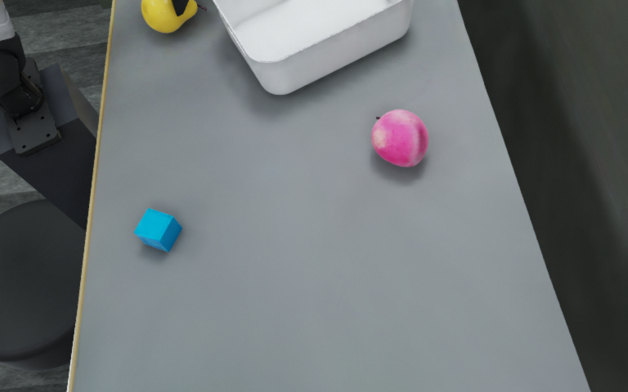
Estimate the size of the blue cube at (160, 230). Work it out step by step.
Physical size ≈ 5.5 cm
Opposite edges: (140, 219), (176, 239)
Size in the image = √((176 − 140)² + (239 − 219)²) = 41 px
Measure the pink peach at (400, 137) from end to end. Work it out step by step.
Physical size ≈ 7.6 cm
Opposite edges: (373, 128), (427, 146)
Size in the image = √((427 − 373)² + (146 − 128)²) = 57 px
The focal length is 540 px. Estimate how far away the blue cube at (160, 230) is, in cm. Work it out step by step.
Distance = focal length × physical size / size in the image = 540 × 5.5 / 41 = 72.4 cm
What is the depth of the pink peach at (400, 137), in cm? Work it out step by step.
Distance = focal length × physical size / size in the image = 540 × 7.6 / 57 = 72.0 cm
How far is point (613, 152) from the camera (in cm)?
79.1
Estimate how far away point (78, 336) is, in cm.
69.9
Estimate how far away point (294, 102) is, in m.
0.833
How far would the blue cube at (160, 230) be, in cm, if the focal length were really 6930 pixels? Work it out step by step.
Distance = focal length × physical size / size in the image = 6930 × 5.5 / 41 = 929.6 cm
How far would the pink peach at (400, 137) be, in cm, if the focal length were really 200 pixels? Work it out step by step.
Distance = focal length × physical size / size in the image = 200 × 7.6 / 57 = 26.7 cm
